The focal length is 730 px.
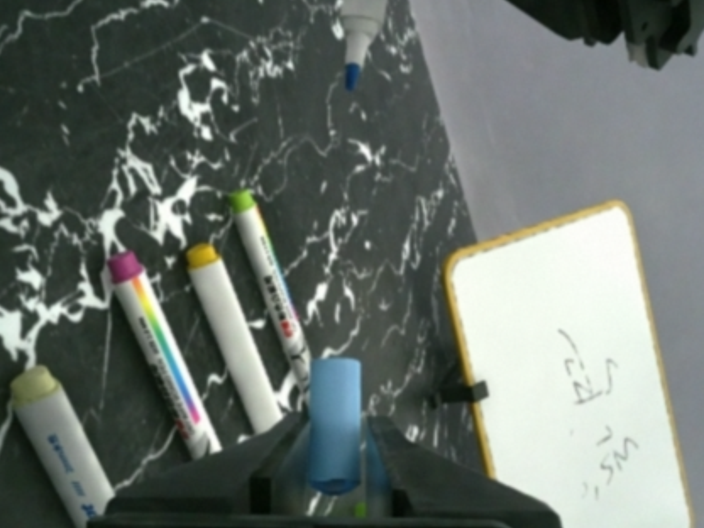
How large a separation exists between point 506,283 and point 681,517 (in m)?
0.280

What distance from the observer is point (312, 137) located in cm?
39.7

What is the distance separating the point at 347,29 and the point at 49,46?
98mm

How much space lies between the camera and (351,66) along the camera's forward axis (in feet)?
0.650

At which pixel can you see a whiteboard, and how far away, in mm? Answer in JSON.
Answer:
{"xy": [594, 440], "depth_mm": 569}

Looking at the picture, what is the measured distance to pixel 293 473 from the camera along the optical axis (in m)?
0.141

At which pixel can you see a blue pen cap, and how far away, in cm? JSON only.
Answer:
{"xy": [330, 474], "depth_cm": 16.3}

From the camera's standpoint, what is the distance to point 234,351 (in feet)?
0.926

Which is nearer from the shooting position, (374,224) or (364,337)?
(364,337)

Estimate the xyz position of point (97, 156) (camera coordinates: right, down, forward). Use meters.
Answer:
(-0.084, -0.036, 0.240)

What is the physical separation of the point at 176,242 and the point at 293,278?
0.290 feet

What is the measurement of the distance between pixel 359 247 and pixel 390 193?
0.257 ft

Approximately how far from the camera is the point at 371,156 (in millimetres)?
476

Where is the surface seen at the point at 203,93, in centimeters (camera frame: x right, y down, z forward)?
(-6.2, -7.2, 30.5)

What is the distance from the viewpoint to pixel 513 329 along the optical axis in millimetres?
526

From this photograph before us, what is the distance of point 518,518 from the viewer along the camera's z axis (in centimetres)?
10.7

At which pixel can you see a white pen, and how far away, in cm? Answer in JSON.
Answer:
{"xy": [261, 412], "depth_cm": 29.2}

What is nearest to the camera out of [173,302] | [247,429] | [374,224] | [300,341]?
[173,302]

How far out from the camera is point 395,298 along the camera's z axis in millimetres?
471

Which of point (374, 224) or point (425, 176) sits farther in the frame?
point (425, 176)
